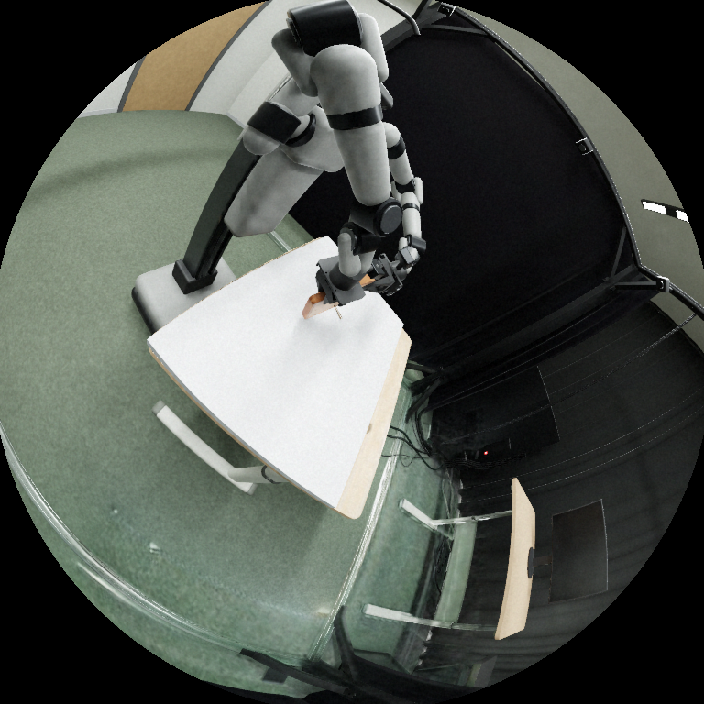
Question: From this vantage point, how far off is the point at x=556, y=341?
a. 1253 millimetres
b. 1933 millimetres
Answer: a

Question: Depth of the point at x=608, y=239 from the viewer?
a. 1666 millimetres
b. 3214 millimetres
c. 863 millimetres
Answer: c

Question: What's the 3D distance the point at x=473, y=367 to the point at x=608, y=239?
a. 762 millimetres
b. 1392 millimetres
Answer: b

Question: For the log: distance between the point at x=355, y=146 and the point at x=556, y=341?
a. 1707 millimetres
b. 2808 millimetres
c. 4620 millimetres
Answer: a

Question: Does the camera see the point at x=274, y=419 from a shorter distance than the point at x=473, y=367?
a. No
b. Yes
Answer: b

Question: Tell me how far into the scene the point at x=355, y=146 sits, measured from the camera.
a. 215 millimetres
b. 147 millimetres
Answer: a

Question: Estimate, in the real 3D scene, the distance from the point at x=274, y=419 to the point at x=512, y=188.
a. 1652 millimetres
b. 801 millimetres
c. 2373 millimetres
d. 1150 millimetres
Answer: a

